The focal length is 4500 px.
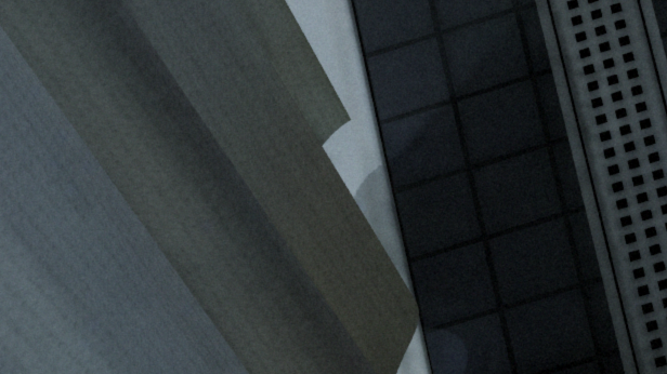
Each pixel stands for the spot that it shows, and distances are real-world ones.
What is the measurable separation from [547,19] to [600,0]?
0.035 metres

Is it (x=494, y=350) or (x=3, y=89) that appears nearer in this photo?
(x=3, y=89)

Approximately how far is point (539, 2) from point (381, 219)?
0.571 feet

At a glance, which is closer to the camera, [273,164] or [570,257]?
[273,164]

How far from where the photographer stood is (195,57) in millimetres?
2325

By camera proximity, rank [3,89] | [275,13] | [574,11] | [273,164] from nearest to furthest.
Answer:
[3,89]
[273,164]
[275,13]
[574,11]

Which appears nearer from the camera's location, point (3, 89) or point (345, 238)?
point (3, 89)

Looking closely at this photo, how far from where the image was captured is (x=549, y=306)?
269.1 cm

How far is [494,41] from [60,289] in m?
1.039

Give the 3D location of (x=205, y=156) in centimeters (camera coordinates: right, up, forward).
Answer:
(-6.0, 1.5, 211.9)

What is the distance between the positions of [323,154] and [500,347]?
9.86 inches

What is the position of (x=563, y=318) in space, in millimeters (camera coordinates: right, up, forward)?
(137, -78, 2684)

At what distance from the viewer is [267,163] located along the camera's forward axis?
2424mm

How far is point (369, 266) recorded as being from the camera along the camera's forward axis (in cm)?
256.2

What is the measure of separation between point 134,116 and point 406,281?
68.3cm

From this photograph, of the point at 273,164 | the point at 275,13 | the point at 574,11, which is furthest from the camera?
the point at 574,11

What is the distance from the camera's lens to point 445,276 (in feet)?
8.931

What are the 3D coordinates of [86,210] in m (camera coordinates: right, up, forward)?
(-0.100, -0.009, 1.821)

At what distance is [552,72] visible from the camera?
2.771m

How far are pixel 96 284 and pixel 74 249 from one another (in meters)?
0.026

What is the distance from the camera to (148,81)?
2057 mm

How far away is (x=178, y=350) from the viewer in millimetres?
1915

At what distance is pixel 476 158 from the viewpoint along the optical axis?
2.758 metres
